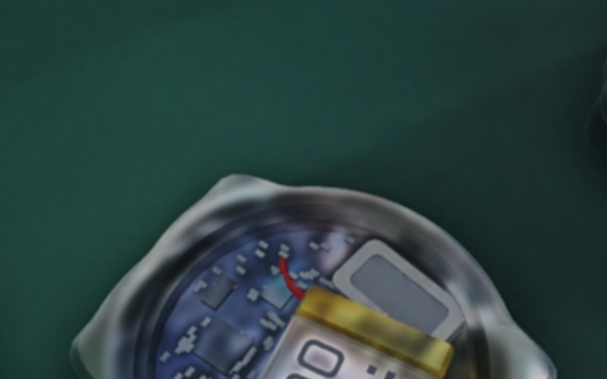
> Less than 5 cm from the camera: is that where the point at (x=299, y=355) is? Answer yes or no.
No.
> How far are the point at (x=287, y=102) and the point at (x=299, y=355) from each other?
4.3 cm.
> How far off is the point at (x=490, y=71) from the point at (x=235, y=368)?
5.9 cm.
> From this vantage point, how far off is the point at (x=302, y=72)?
13.6 cm.
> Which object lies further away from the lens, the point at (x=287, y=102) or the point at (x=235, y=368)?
The point at (x=287, y=102).
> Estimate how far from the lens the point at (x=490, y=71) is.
13.6 cm.
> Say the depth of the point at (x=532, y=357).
10.1 cm.
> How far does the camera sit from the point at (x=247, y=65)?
13.7 cm.
